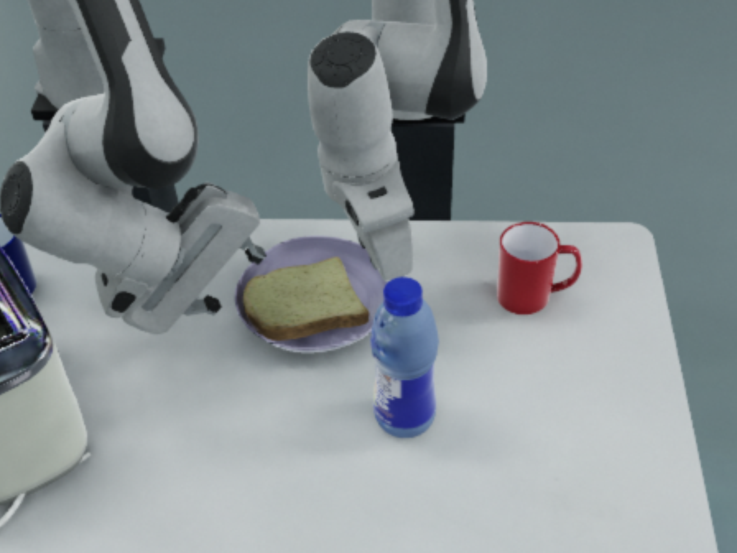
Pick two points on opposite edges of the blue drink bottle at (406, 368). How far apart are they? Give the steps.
Physical size ≈ 6.2 cm
Edge pixels: (376, 370), (434, 367)
Size in pixels = √((434 − 376)² + (370 − 367)²) = 58 px
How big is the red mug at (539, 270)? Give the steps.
Physical size ≈ 10.9 cm
Edge pixels: (539, 224), (539, 310)
Size in pixels = 310 − 224 = 86 px
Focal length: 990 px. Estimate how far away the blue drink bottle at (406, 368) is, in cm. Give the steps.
Distance from the camera = focal length × physical size ÷ size in pixels = 990 × 6.2 ÷ 58 = 105.8 cm
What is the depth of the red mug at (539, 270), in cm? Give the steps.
Distance from the camera = focal length × physical size ÷ size in pixels = 990 × 10.9 ÷ 86 = 125.5 cm
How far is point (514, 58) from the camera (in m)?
2.791
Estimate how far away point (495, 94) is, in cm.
268.1
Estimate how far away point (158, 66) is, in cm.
96.4
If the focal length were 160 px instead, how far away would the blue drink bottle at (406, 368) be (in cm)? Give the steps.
Distance from the camera = focal length × physical size ÷ size in pixels = 160 × 6.2 ÷ 58 = 17.1 cm
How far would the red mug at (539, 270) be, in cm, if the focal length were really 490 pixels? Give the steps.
Distance from the camera = focal length × physical size ÷ size in pixels = 490 × 10.9 ÷ 86 = 62.1 cm
